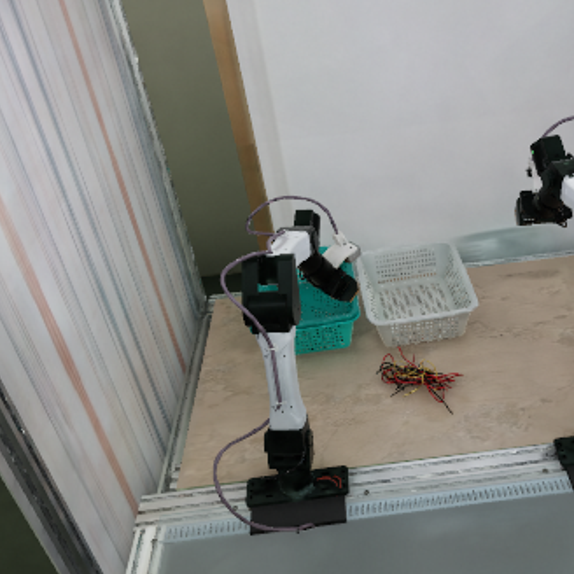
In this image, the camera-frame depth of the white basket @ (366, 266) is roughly 195 centimetres.
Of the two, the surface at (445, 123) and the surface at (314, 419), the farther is the surface at (445, 123).
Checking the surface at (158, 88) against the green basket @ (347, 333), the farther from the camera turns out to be the surface at (158, 88).
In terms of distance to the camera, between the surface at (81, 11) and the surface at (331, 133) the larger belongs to the surface at (331, 133).
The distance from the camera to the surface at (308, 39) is 181 centimetres.
